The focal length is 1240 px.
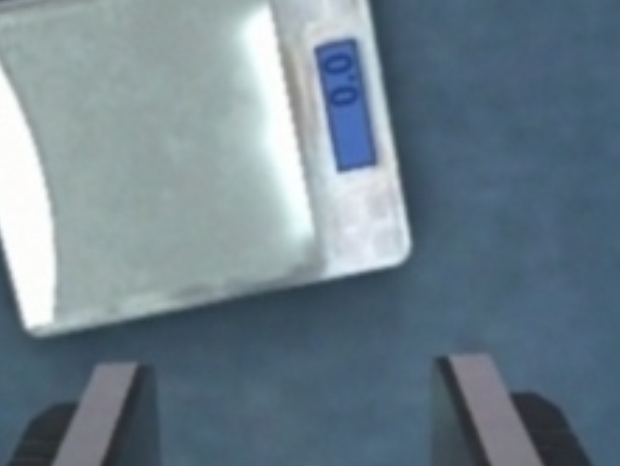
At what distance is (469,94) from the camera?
15.24 inches

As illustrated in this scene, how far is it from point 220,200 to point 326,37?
5.9cm

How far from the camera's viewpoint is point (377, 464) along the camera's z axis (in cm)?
42.6

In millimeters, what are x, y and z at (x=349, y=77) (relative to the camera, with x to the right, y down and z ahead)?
(11, -46, 367)

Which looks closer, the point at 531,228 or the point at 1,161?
the point at 1,161

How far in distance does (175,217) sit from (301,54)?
63 millimetres

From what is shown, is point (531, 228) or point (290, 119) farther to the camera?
point (531, 228)

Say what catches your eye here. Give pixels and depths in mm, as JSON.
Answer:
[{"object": "digital kitchen scale", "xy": [96, 82], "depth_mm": 367}]

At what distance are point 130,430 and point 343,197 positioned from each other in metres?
0.248

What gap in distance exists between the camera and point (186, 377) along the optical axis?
1.365 feet

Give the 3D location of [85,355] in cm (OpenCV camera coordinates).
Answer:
(-7.5, 4.1, 41.3)

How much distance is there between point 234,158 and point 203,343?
2.82 inches

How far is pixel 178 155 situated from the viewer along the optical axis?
0.374 metres

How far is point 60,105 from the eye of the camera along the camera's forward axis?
0.369m

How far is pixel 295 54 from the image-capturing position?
1.199 feet

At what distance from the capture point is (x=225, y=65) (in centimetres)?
36.5

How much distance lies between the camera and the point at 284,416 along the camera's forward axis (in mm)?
421
